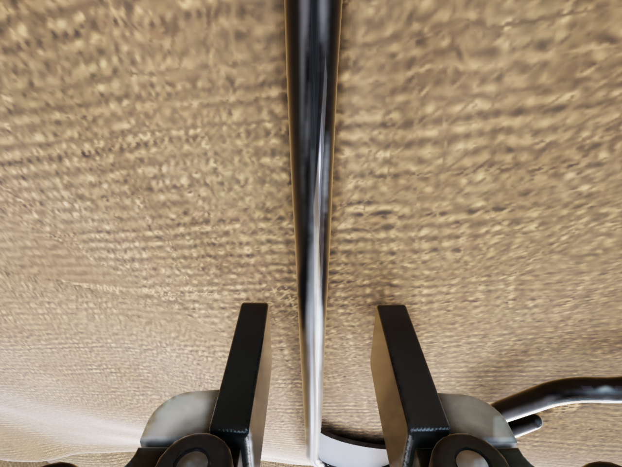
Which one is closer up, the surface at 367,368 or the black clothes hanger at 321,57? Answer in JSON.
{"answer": "black clothes hanger at 321,57"}
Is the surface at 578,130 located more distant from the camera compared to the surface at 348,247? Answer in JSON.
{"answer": false}
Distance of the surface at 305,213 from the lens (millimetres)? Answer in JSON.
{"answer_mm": 66}
